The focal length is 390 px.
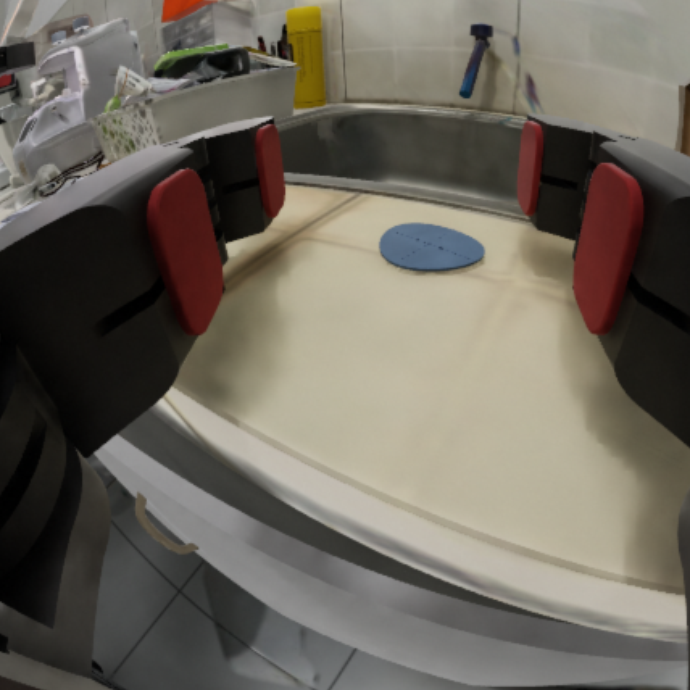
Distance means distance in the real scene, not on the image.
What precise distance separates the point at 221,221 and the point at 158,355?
0.071m

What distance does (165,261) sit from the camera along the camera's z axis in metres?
0.068

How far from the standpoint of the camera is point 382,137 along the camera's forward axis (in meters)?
0.551

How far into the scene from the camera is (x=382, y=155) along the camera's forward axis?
0.569 meters

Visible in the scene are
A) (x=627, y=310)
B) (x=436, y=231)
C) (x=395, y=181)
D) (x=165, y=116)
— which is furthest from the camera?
(x=395, y=181)

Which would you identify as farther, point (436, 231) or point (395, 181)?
point (395, 181)

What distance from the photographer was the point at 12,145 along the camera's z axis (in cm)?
54.4

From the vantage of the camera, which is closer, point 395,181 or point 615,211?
point 615,211

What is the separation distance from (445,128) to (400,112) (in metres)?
0.076

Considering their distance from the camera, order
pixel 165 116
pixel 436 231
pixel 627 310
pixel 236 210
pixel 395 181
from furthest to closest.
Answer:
pixel 395 181, pixel 165 116, pixel 436 231, pixel 236 210, pixel 627 310

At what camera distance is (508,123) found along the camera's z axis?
17.40 inches

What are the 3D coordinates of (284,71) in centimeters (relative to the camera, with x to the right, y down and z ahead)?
(-10.0, -38.9, 46.6)

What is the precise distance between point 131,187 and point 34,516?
5.4cm

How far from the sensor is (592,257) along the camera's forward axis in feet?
0.230

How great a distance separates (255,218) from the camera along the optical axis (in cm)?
13.2

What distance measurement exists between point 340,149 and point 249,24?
39.2 centimetres

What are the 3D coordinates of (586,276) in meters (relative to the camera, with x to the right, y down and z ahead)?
(0.053, -0.015, 0.074)

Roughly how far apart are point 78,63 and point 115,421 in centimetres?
66.9

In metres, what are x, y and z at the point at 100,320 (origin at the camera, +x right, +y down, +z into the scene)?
(-0.044, -0.004, 0.061)

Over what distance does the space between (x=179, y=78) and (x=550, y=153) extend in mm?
500

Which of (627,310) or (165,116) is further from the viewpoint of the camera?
(165,116)

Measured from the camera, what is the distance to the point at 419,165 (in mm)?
547

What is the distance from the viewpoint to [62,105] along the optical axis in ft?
1.375
